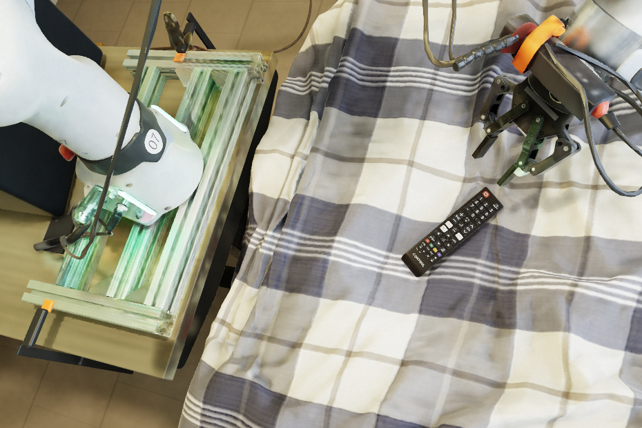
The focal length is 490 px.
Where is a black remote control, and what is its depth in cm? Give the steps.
Pixel: (426, 260)
Opposite edges: (408, 268), (495, 196)
Size in pixels = sqrt((495 - 408)^2 + (268 - 196)^2) = 113 px
Physical size: about 17.0 cm
Distance = focal length * physical size / size in pixels = 490 * 17.0 / 113 = 73.7 cm
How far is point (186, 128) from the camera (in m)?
0.832
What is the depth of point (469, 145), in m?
0.765
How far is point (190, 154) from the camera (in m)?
0.784
